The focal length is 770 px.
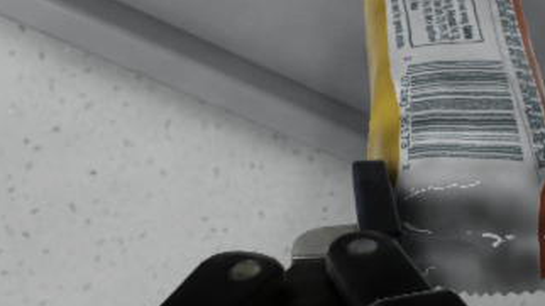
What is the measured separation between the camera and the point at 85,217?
288mm

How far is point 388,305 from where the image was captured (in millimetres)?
98

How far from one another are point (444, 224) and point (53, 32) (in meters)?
0.153

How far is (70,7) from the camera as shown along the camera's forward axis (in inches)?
10.03

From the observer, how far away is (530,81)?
176 mm

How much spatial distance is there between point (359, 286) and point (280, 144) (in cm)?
19.1

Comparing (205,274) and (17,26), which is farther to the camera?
(17,26)

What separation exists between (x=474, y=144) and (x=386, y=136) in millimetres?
20

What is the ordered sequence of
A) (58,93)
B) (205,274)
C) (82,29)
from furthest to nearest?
(58,93) → (82,29) → (205,274)

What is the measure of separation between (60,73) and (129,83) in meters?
0.024

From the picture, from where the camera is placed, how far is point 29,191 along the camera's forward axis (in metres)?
0.281

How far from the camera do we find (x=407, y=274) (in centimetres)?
11.3

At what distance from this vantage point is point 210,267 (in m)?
0.119

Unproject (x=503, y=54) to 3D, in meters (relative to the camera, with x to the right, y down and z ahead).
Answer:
(0.055, -0.023, 0.181)

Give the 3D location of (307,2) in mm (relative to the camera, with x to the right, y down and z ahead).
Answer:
(13, -57, 288)

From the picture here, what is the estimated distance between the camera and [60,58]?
276 millimetres

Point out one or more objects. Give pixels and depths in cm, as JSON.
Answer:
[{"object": "chocolate bar", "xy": [439, 29], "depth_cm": 18.8}]
